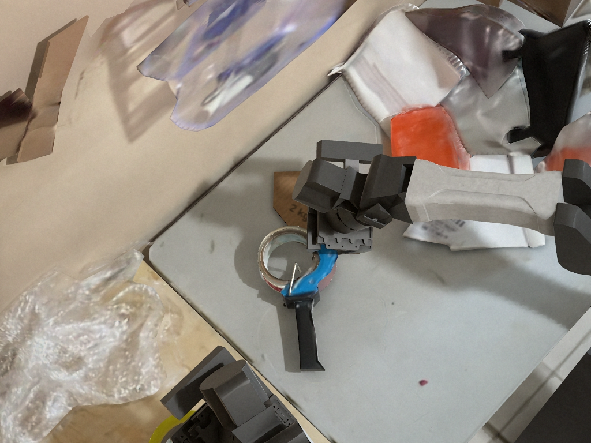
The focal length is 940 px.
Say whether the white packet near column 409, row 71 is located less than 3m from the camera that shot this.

Yes

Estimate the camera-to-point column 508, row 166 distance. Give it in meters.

1.56m

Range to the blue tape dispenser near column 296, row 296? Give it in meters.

1.40m

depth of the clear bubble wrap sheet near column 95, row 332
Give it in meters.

1.39m

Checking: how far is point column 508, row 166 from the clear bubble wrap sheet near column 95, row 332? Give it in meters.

0.72m

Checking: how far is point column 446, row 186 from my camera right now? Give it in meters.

1.13m

